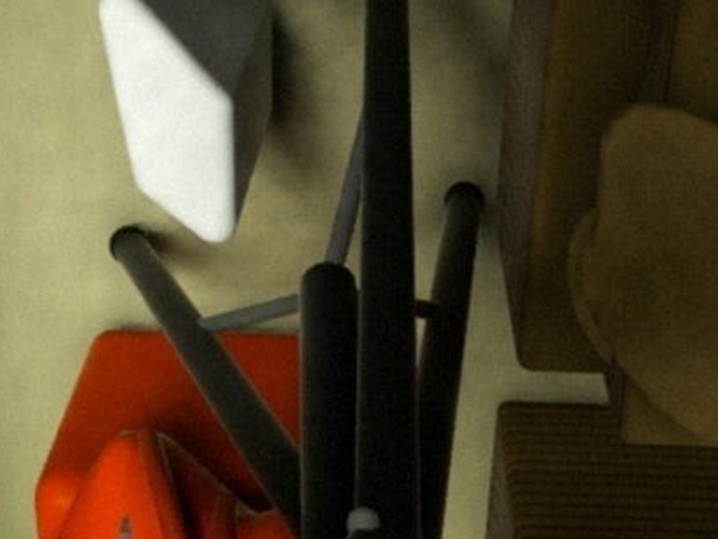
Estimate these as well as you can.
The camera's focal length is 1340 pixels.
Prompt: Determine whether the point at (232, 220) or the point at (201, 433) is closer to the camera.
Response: point at (232, 220)

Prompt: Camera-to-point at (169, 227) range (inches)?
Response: 15.8

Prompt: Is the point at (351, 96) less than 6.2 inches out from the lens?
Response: No.

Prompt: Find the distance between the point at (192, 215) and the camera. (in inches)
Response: 12.1

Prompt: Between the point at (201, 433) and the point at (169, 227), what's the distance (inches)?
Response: 2.8

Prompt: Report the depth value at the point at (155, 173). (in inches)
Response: 11.9

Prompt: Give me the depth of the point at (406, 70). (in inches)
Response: 11.1

